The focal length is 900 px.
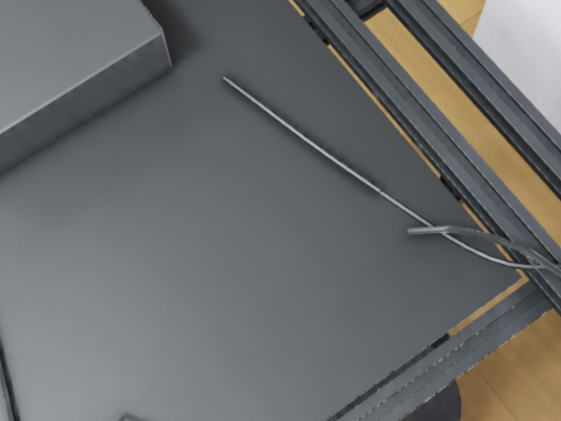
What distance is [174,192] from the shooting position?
33.20 inches

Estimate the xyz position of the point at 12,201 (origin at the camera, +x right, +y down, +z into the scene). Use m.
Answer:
(-0.255, -0.008, 0.843)

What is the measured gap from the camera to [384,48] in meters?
0.863

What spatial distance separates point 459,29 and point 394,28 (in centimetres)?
92.3

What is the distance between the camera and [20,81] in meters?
0.807

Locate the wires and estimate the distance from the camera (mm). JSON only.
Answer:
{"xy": [281, 122], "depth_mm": 858}

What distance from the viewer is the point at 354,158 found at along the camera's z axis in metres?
0.852

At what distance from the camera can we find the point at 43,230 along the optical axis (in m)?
0.833

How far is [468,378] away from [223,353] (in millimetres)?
852

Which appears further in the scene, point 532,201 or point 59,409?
point 532,201

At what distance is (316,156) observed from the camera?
853 mm

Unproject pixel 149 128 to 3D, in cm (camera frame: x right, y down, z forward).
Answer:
(-12.7, -7.9, 86.6)

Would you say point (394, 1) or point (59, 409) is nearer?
point (59, 409)

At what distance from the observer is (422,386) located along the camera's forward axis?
78.8 cm

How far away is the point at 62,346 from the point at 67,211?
12.7 cm

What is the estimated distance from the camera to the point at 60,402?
78.0 cm

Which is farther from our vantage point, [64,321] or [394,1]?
[394,1]

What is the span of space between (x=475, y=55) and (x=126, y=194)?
1.169 feet
